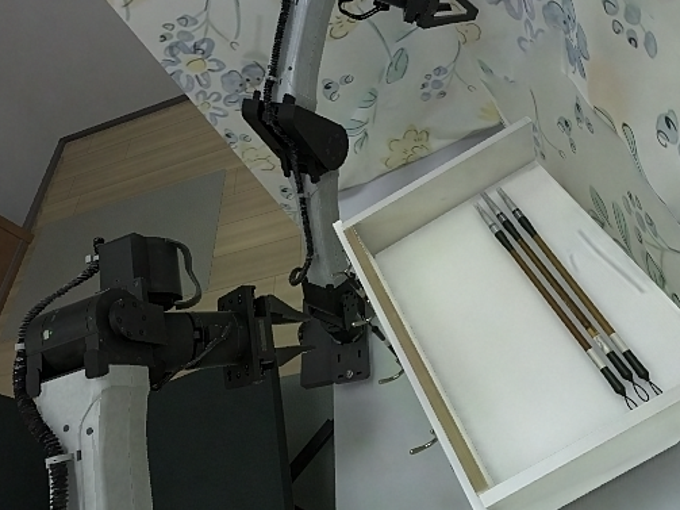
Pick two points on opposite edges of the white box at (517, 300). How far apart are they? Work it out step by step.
Real size ≈ 39.6 cm
Opposite edges: (433, 170), (627, 470)
Apparent size = √((627 - 433)² + (470 - 170)²) = 357 px
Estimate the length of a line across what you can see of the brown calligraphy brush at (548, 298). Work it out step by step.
Real size ≈ 26.3 cm
Opposite edges: (473, 202), (627, 398)
Apparent size = √((627 - 473)² + (398 - 202)²) = 249 px
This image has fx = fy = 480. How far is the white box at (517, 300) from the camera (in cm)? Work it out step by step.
Depth = focal length · real size / apparent size = 480 · 39.6 / 357 = 53.2 cm
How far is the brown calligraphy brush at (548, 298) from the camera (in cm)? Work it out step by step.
Depth = focal length · real size / apparent size = 480 · 26.3 / 249 = 50.7 cm
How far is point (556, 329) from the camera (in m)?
0.48
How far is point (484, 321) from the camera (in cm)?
50.4
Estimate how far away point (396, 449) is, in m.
0.78
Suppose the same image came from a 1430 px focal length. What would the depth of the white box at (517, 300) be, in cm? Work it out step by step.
Depth = focal length · real size / apparent size = 1430 · 39.6 / 357 = 158.6 cm
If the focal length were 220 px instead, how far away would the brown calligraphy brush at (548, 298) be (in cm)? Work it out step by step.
Depth = focal length · real size / apparent size = 220 · 26.3 / 249 = 23.2 cm
